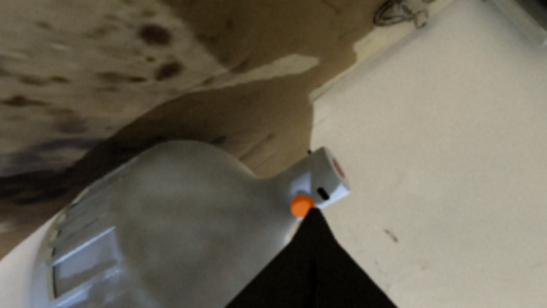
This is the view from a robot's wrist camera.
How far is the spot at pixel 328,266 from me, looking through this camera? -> Looks like 6.1cm.
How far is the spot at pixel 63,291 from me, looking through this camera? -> Looks like 10.7cm.
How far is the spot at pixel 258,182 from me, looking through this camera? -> Looks like 13.4cm.
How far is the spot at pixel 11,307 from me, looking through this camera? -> Looks like 12.1cm.
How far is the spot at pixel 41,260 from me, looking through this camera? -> Looks like 11.7cm.
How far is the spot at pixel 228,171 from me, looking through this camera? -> Looks like 14.2cm.
